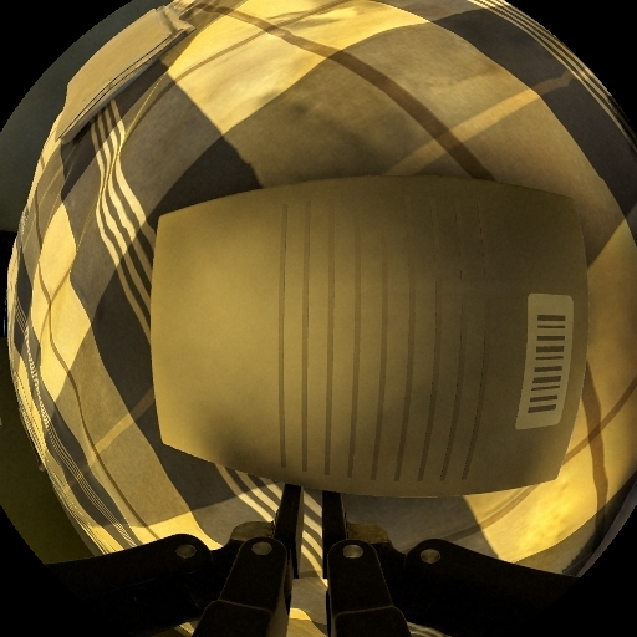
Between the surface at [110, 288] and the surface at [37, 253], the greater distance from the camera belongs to the surface at [37, 253].
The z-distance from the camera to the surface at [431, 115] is 7.4 centimeters.
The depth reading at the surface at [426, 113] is 7.5 centimeters.
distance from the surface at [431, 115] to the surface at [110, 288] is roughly 20.0 centimeters
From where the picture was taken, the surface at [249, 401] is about 8.0 centimeters away.
